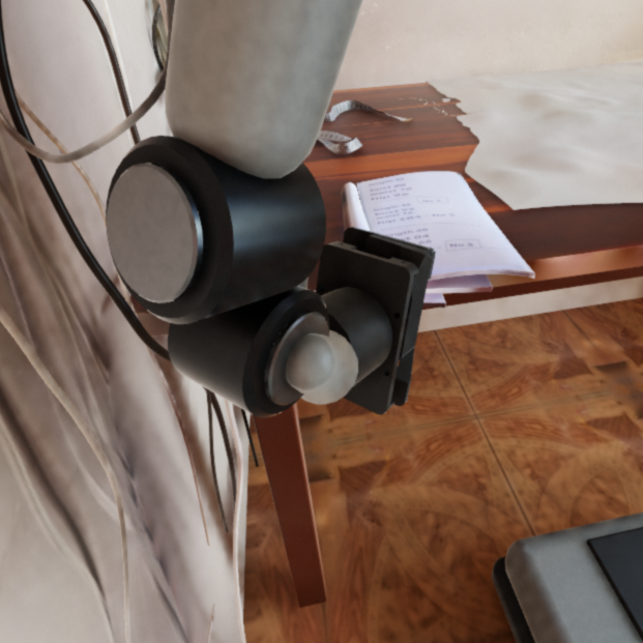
When the cream fabric at <601, 149> and the surface at <318, 195> are compared by distance to the camera, the closer is the surface at <318, 195>.
The z-distance from the camera to the surface at <175, 242> is 145mm.
The surface at <216, 8> is at a depth of 118mm.
Seen from the camera, of the surface at <319, 67> and the surface at <191, 343> the further one is the surface at <191, 343>.
From where the picture was taken, the surface at <2, 122> is about 244mm away.
Between the surface at <191, 343> and the cream fabric at <601, 149>, the distance is 672mm.
From where the picture was taken, the surface at <407, 176> is about 527mm away.
